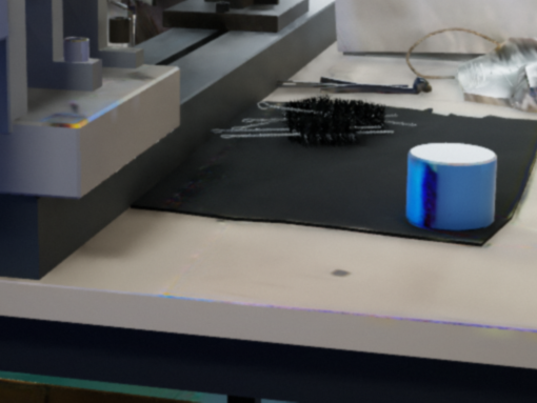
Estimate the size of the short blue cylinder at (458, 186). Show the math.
Physical size ≈ 4.8 cm
Edges: (407, 185), (495, 188)
Apparent size = sqrt((495 - 407)^2 + (188 - 185)^2) = 88 px
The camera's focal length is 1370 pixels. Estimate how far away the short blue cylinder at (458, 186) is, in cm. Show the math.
Depth = focal length * physical size / apparent size = 1370 * 4.8 / 88 = 74.7 cm
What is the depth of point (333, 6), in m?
1.373
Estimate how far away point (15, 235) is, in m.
0.666
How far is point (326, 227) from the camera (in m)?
0.758
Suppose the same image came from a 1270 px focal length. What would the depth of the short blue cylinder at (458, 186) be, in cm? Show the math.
Depth = focal length * physical size / apparent size = 1270 * 4.8 / 88 = 69.3 cm
